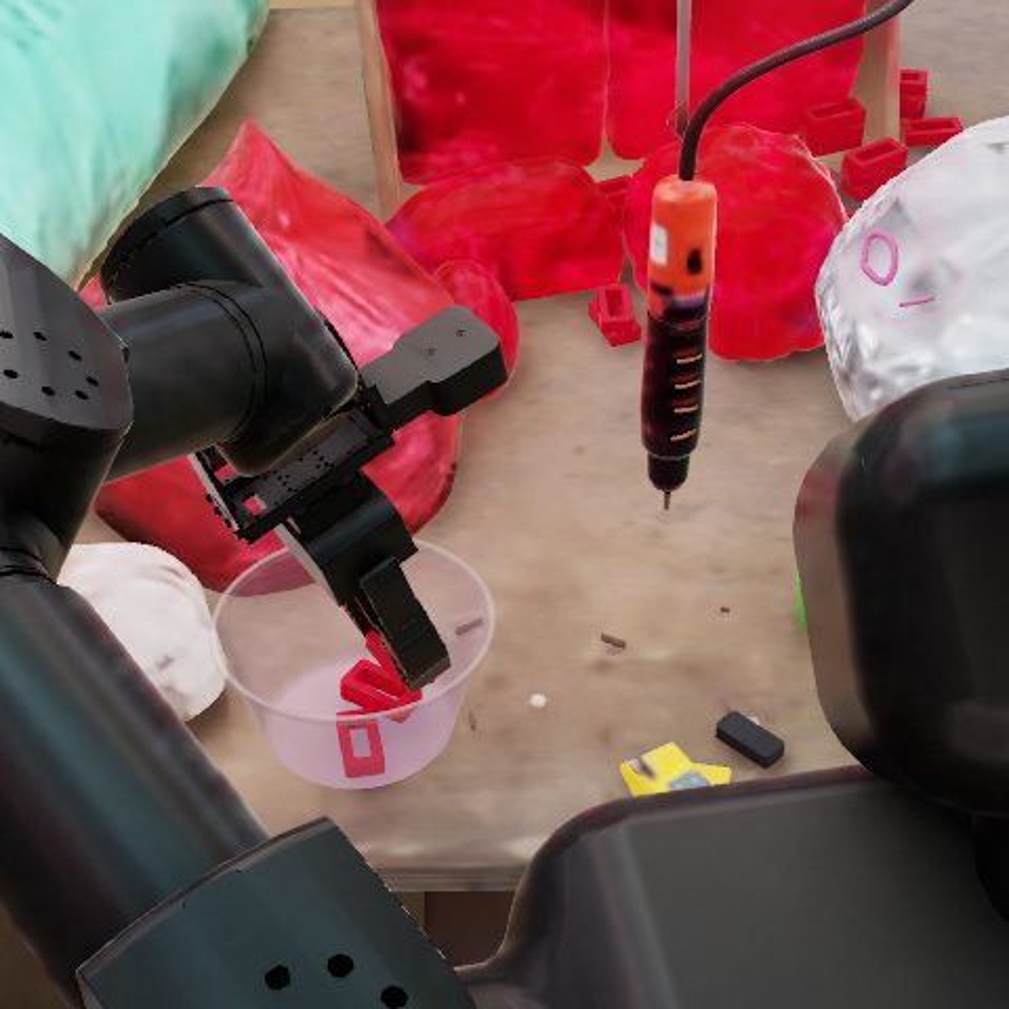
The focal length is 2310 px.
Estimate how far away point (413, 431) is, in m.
1.502
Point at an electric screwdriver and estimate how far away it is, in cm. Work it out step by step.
Pixel: (663, 404)
Edge pixels: (645, 340), (705, 343)
Apparent span = √((705 − 645)² + (343 − 340)²) = 60 px
True span ≈ 3.4 cm
Depth = focal length × true span ÷ apparent span = 2310 × 3.4 ÷ 60 = 130.9 cm
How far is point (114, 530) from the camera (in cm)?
155.0
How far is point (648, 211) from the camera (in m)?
1.672
